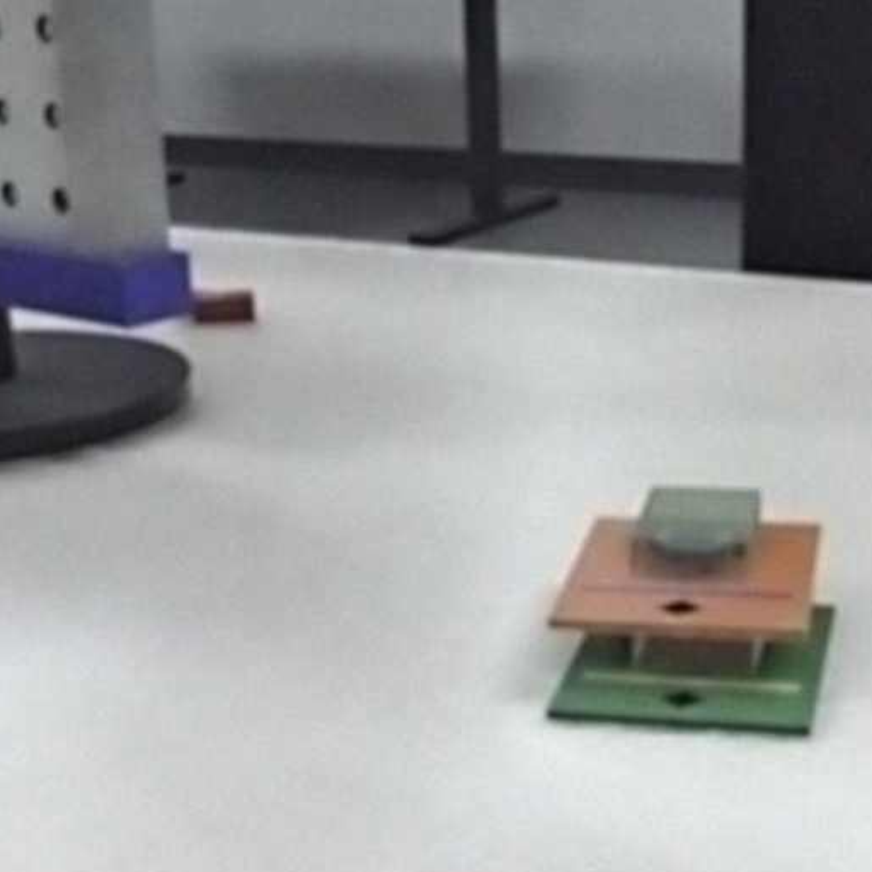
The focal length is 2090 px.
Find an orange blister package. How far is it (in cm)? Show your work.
Location: (714, 566)
Edges: (577, 556), (817, 566)
Apparent size = sqrt((817 - 577)^2 + (566 - 556)^2) = 240 px
Real size: about 5.4 cm
Distance = focal length * real size / apparent size = 2090 * 5.4 / 240 = 47.0 cm
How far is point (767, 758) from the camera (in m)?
0.409
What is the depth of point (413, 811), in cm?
39.1
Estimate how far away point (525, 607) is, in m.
0.495
